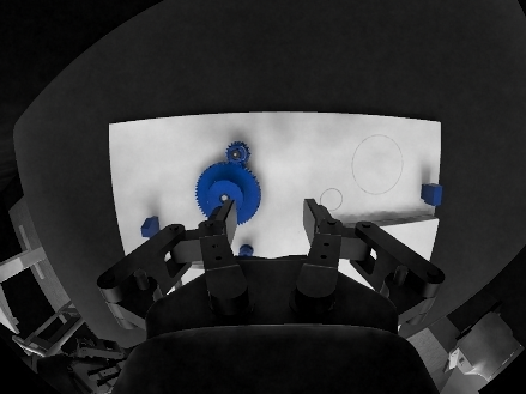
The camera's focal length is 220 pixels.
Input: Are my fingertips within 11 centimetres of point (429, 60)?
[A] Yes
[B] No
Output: B
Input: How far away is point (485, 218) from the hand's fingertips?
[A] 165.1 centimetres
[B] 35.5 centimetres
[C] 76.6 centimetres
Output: B
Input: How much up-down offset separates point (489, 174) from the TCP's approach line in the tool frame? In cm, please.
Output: Up 1.1 centimetres
